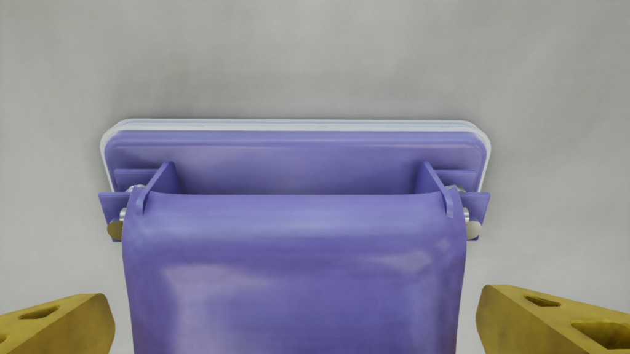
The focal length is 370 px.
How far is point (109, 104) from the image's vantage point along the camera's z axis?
0.097 metres

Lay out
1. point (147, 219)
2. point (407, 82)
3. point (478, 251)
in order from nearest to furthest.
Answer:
point (147, 219), point (407, 82), point (478, 251)

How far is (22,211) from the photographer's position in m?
0.113

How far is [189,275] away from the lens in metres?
0.074

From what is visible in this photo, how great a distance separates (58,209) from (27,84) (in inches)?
1.53

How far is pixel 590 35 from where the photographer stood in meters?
0.092

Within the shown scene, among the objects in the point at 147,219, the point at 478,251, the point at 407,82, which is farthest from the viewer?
the point at 478,251

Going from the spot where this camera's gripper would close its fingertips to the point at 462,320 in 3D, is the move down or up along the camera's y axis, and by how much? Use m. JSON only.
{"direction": "down", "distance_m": 0.023}

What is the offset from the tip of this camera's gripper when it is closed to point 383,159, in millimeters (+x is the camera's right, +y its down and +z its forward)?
(22, -37, 2)

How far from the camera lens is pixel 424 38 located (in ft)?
0.299

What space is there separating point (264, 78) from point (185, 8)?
0.024 m

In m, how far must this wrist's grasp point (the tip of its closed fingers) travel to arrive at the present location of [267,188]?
0.031

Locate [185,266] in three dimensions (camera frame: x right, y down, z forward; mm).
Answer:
(-26, 18, 73)

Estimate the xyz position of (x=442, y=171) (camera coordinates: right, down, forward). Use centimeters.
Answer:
(3.2, -0.1, 9.3)

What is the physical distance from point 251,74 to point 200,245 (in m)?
0.046

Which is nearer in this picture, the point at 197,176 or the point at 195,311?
the point at 195,311

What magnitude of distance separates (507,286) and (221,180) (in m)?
0.076

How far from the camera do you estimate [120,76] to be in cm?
9.4

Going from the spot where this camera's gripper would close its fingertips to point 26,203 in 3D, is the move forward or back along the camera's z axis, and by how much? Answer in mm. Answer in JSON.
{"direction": "forward", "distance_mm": 18}

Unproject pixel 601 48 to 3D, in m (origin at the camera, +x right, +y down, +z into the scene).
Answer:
(0.073, -0.033, 0.093)

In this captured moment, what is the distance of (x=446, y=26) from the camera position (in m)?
0.090

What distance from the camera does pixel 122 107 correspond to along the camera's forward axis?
0.098 metres

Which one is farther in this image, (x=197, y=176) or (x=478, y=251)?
(x=478, y=251)

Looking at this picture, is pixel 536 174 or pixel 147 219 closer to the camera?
pixel 147 219

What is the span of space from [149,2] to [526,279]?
14.7 centimetres

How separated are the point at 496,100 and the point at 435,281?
54 mm

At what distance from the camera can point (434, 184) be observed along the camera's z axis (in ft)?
0.278
